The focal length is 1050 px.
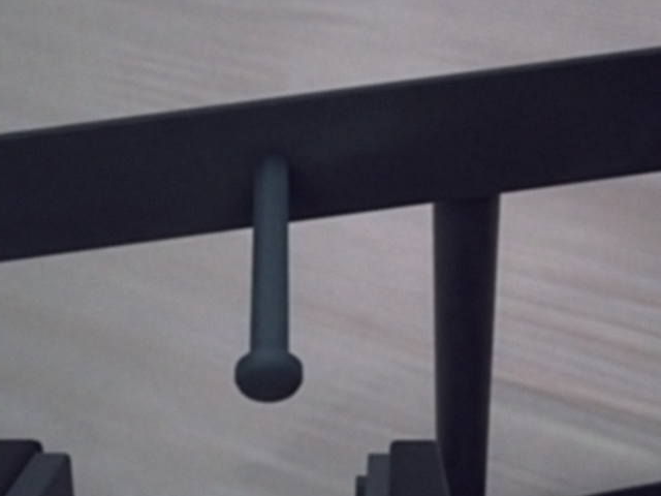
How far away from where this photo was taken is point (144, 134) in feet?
0.503

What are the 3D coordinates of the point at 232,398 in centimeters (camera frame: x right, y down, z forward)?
(-3.2, 5.0, 35.4)

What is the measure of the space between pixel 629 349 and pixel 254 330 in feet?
0.819

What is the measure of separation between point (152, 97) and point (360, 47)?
0.320 ft

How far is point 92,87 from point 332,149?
0.337 m

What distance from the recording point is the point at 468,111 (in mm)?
154

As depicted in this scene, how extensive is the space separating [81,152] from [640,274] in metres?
0.271

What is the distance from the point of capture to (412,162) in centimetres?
16.1

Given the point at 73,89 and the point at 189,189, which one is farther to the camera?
the point at 73,89

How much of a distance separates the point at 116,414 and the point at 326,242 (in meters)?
0.101

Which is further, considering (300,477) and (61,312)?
(61,312)

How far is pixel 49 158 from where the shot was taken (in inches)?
6.12

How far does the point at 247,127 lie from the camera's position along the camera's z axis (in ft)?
0.504

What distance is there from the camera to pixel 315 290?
1.259 feet

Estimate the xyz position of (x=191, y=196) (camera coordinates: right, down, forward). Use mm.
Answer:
(-21, -8, 163)

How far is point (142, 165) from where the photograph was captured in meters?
0.158

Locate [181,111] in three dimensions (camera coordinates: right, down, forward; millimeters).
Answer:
(-21, -20, 152)

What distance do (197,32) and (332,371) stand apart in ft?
0.686

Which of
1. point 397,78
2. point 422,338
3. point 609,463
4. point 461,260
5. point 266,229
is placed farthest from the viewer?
point 397,78

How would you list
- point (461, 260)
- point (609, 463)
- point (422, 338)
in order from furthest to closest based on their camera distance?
point (422, 338)
point (609, 463)
point (461, 260)

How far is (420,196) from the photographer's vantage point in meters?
0.167

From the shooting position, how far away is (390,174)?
163mm

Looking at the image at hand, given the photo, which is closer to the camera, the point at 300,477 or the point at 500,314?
the point at 300,477
